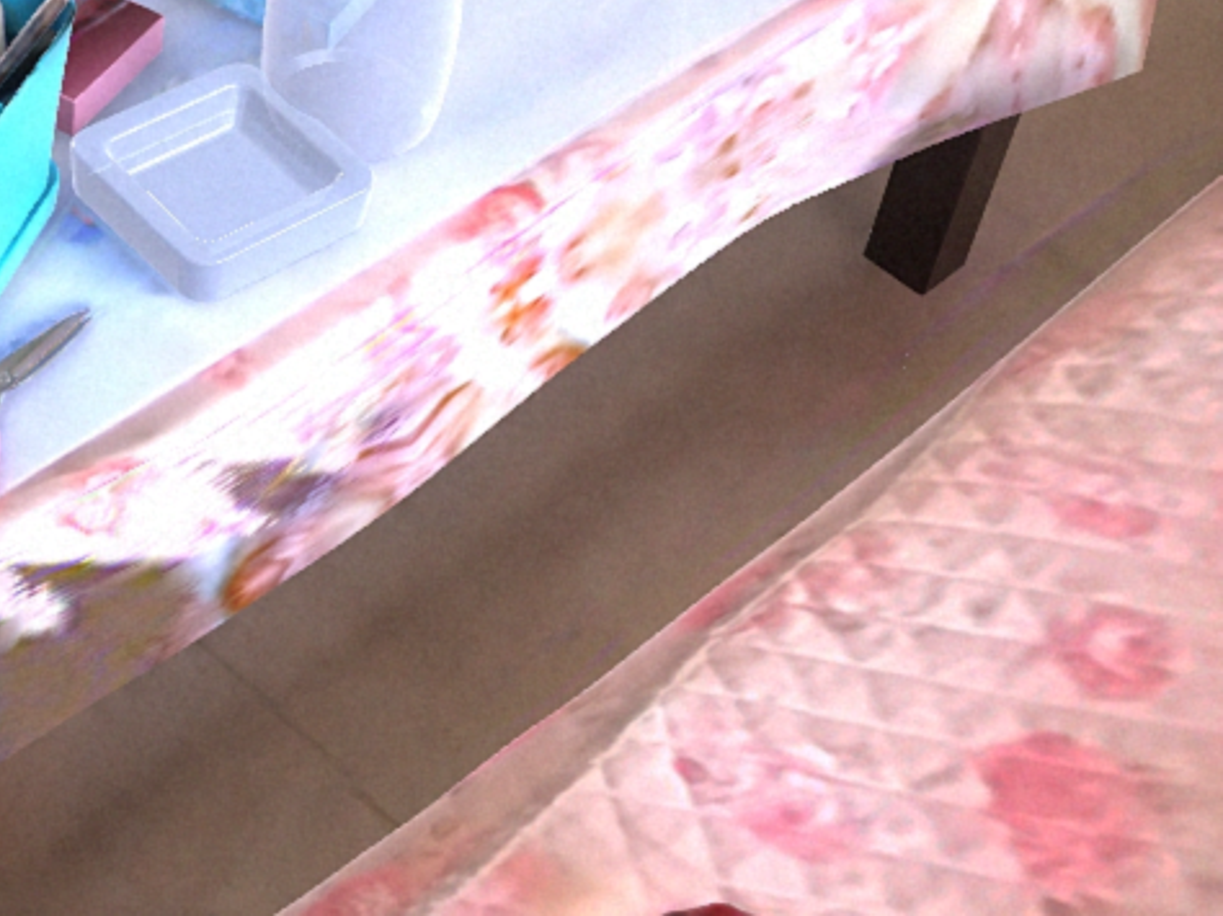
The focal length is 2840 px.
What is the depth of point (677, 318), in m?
2.153
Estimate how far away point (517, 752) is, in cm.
134.1
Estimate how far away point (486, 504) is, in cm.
199.5
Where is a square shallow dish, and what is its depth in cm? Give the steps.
Pixel: (202, 163)
Opposite edges: (114, 232), (326, 126)
Size in the image = sqrt((326 - 114)**2 + (232 - 126)**2) = 237 px
Real size ~ 12.8 cm
Distance = focal length * real size / size in the image = 2840 * 12.8 / 237 = 153.4 cm
